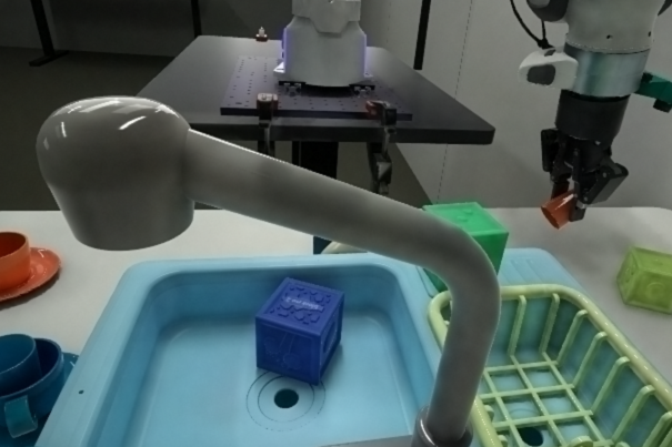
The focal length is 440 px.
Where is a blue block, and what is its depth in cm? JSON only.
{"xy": [294, 342], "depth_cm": 32.8}
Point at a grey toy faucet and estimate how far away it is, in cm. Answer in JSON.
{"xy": [120, 195], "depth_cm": 9.6}
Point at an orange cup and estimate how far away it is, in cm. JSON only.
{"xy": [558, 214], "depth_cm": 58.8}
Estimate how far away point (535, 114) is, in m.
1.26
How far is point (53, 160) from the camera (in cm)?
9.2
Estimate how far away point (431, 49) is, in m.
2.18
